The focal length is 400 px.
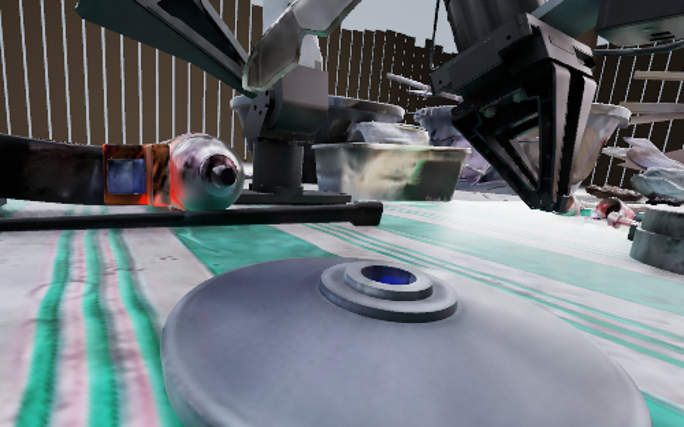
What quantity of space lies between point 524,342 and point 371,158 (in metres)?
0.486

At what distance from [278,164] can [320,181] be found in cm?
19.4

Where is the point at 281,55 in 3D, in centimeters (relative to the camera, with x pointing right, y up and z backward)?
(-2.5, 6.2, -15.9)

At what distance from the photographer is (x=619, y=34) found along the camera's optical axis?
0.237 m

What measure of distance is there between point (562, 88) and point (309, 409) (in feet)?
0.827

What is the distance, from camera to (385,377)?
0.075m

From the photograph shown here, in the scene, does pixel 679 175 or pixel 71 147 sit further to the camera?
pixel 679 175

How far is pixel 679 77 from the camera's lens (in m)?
1.323

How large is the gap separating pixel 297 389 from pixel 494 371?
4.0 cm

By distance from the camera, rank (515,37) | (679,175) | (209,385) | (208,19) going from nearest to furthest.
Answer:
(209,385), (208,19), (515,37), (679,175)

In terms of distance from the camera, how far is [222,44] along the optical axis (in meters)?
0.200

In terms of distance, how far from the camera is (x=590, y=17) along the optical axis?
0.269 m

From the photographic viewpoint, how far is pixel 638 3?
21.9cm

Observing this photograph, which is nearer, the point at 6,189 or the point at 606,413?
the point at 606,413

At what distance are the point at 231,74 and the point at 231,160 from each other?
0.085m

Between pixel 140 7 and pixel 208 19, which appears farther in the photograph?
pixel 208 19

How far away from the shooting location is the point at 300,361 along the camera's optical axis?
7.7cm

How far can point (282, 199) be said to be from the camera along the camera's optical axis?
47.0 centimetres

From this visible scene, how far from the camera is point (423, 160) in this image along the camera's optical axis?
2.024 feet

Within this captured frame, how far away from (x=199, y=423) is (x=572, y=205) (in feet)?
1.909

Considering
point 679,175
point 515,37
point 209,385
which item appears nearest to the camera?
point 209,385

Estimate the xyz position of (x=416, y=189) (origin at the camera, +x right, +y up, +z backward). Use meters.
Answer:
(0.109, 0.034, -0.627)

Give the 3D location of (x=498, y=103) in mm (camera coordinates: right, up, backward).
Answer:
(96, 68, -271)
